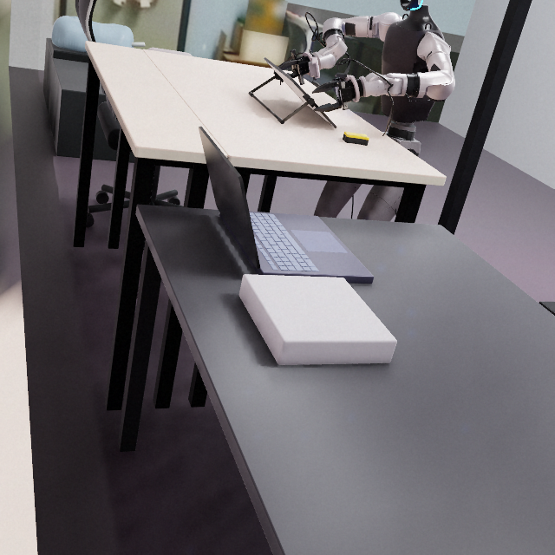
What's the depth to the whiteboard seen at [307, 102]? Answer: 1.963 meters
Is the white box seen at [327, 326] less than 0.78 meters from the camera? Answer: no
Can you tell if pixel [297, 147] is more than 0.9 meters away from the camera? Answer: yes
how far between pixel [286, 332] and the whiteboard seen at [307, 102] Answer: 1.030 meters
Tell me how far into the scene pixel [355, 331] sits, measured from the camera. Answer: 1.152 meters
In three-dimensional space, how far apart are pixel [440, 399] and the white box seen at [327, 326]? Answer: 0.207 meters
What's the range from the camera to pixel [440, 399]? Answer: 1.108 meters
